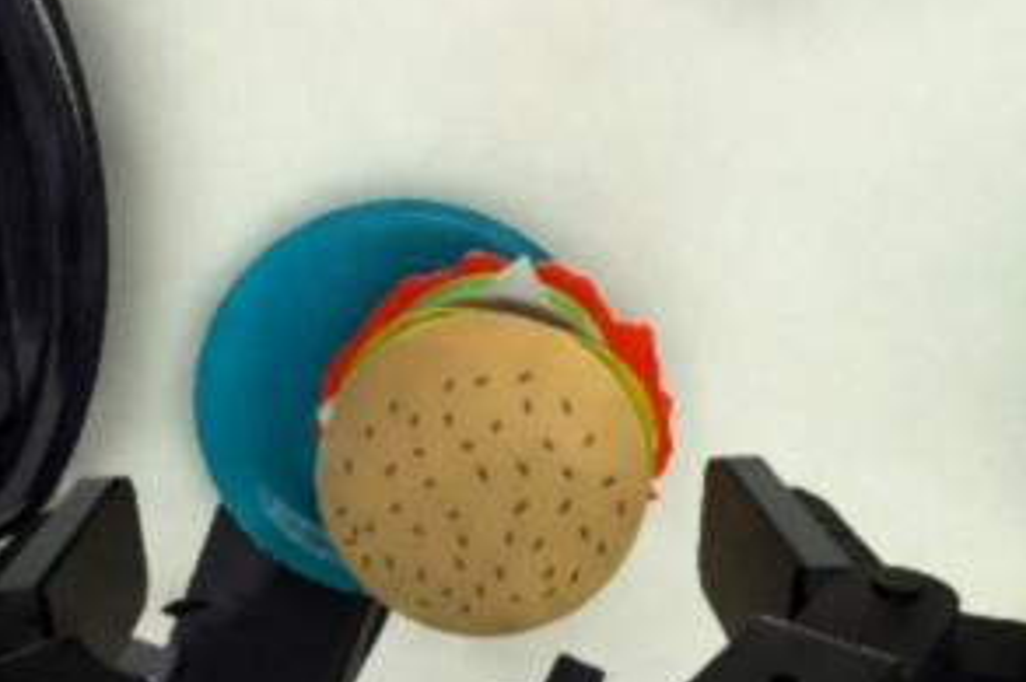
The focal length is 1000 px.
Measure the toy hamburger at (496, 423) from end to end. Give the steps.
Actual size ≈ 8.1 cm
Edge pixels: (401, 614), (572, 273)
Size in pixels = √((572 − 401)² + (614 − 273)²) = 381 px
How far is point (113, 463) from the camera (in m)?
0.256
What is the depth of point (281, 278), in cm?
23.1
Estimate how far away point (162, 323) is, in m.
0.243
